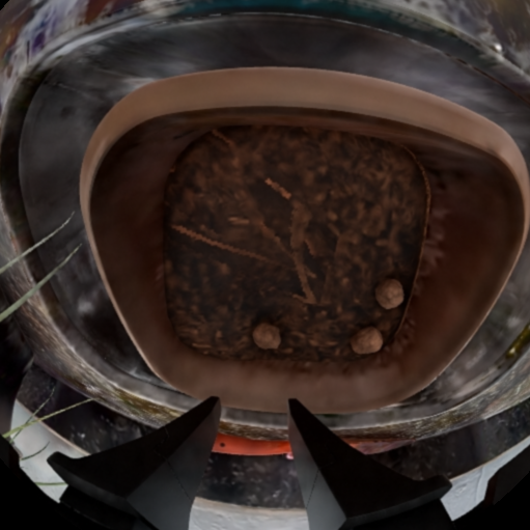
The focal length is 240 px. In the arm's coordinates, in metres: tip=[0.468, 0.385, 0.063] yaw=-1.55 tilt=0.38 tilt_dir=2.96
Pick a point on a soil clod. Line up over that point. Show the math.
Soil clod: at (265, 336)
Going straight down, the gripper lands at: (268, 298)
Offset right in the picture ≈ -0.001 m
Offset up in the picture ≈ -0.022 m
Picture right, in the arm's axes = (cos(yaw), sin(yaw)) = (cos(-1.55), sin(-1.55)) = (0.021, -1.000)
Picture up, in the arm's axes = (-sin(yaw), cos(yaw)) = (1.000, 0.021)
Move = offset right × picture right + offset up × picture up = -0.001 × (0.021, -1.000) + (-0.022) × (1.000, 0.021) = (-0.022, 0.001) m
Target = tip + move = (0.468, 0.385) + (-0.022, 0.001) = (0.446, 0.386) m
Distance to move = √((-0.022)² + 0.001²) = 0.022 m
Lined up to begin with (within 0.02 m)? 0.022 ≥ 0.02, so no
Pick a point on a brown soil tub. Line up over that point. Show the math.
Brown soil tub: at (334, 193)
Going straight down, the gripper lands at: (268, 298)
Offset right in the picture ≈ 0.038 m
Offset up in the picture ≈ 0.071 m
Picture right, in the arm's axes = (cos(yaw), sin(yaw)) = (cos(-1.55), sin(-1.55)) = (0.021, -1.000)
Picture up, in the arm's axes = (-sin(yaw), cos(yaw)) = (1.000, 0.021)
Move = offset right × picture right + offset up × picture up = 0.038 × (0.021, -1.000) + 0.071 × (1.000, 0.021) = (0.072, -0.037) m
Target = tip + move = (0.468, 0.385) + (0.072, -0.037) = (0.540, 0.348) m
Distance to move = √(0.072² + (-0.037)²) = 0.081 m
Lined up to begin with (within 0.02 m)? 0.081 ≥ 0.02, so no
